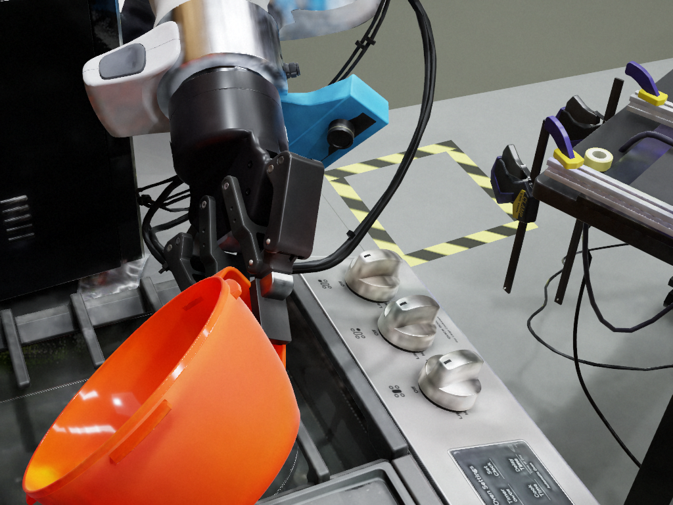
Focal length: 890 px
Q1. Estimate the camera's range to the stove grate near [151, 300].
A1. ~0.736 meters.

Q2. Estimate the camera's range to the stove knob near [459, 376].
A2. ~0.709 meters.

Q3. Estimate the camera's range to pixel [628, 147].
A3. ~1.268 meters.

